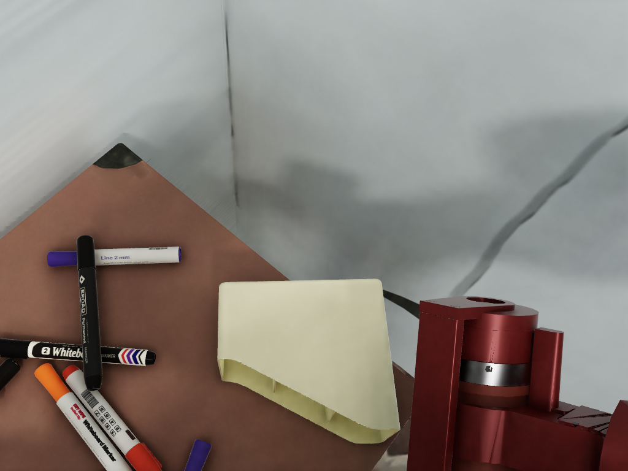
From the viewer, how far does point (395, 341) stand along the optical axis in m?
1.29

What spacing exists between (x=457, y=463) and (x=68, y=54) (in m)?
0.53

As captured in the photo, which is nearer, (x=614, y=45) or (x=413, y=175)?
(x=614, y=45)

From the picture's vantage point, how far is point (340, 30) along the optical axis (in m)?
0.68

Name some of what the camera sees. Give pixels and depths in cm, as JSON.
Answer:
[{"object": "white marker", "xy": [83, 422], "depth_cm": 53.9}, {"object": "cream organiser tray", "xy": [327, 344], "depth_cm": 51.4}, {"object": "black marker", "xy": [46, 352], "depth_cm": 56.2}]

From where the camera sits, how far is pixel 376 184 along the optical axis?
87.8 centimetres

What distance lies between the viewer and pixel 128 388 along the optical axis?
570 millimetres

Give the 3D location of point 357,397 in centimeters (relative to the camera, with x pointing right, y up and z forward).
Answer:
(3.6, -13.2, 49.6)

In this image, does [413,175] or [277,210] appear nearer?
[413,175]

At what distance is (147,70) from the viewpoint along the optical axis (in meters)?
0.74

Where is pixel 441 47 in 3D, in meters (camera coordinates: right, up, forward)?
(0.128, 0.189, 0.611)

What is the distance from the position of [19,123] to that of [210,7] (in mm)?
283

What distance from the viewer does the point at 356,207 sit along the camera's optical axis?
965 mm

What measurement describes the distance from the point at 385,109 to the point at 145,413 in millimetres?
437

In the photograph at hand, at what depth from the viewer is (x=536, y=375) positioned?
361mm

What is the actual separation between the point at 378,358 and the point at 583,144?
29.3 cm

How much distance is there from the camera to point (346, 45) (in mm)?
695

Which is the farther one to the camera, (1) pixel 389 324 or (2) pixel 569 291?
(1) pixel 389 324
